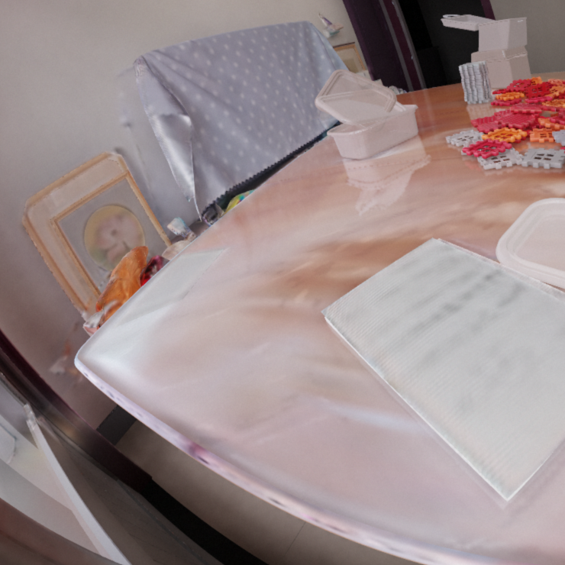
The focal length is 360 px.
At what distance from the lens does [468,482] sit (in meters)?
0.126

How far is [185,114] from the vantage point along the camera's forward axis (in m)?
1.194

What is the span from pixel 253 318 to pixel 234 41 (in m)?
1.598

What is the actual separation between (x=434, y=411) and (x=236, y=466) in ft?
0.375

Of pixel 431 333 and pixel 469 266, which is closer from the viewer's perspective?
pixel 431 333

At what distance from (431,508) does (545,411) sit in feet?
0.222

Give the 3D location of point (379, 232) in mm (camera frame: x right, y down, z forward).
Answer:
(94, -49, 335)

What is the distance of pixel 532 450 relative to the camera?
0.371ft

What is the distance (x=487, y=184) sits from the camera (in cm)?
32.6

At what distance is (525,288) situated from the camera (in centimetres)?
18.5

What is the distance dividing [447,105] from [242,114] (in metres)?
1.005

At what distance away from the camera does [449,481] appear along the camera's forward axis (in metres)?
0.131

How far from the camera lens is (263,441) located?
195 millimetres

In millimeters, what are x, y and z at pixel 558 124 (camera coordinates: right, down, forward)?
(376, -220, 352)

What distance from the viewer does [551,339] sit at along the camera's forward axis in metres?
0.149

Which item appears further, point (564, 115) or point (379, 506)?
point (564, 115)

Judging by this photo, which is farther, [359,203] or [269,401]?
[359,203]
